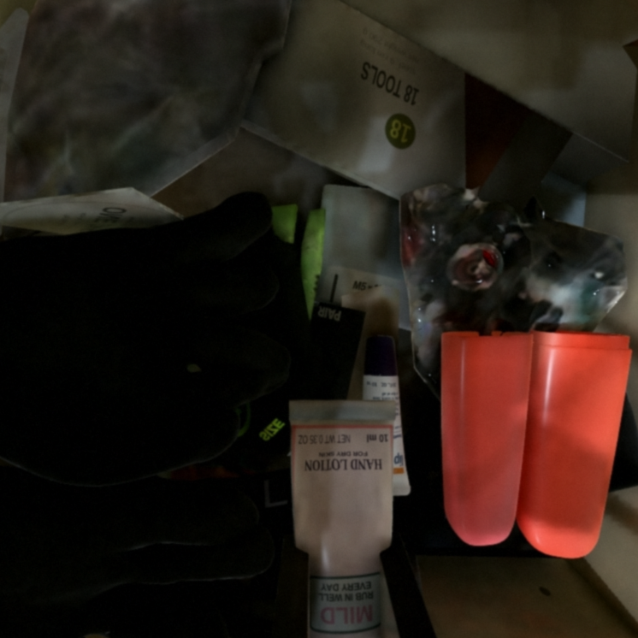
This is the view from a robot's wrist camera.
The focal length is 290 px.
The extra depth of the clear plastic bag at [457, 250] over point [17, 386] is 2.8 inches.
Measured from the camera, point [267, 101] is 6.0 inches away.
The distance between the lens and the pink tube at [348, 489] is 3.1 inches.
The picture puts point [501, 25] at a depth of 6.1 inches.
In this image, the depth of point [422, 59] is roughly 6.0 inches.
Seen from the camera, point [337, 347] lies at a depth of 6.8 inches.
